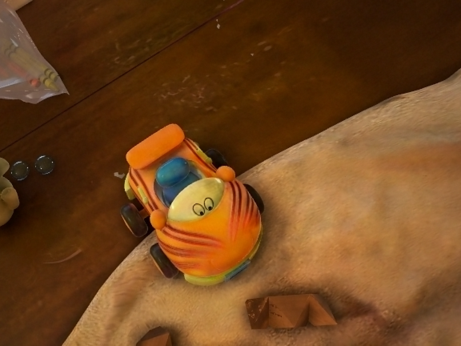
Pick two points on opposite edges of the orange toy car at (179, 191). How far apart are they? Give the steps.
True size ~ 12.4 cm
Edge pixels: (142, 141), (239, 273)
Size in pixels = sqrt((239 - 142)**2 + (273 - 141)**2) = 164 px
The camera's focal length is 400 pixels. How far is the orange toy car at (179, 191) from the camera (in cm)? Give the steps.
Depth = focal length * true size / size in pixels = 400 * 12.4 / 164 = 30.2 cm
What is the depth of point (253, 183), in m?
0.349
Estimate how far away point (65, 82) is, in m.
0.414
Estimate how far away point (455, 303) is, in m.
0.308
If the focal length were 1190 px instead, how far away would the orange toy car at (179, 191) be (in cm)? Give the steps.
Depth = focal length * true size / size in pixels = 1190 * 12.4 / 164 = 90.0 cm
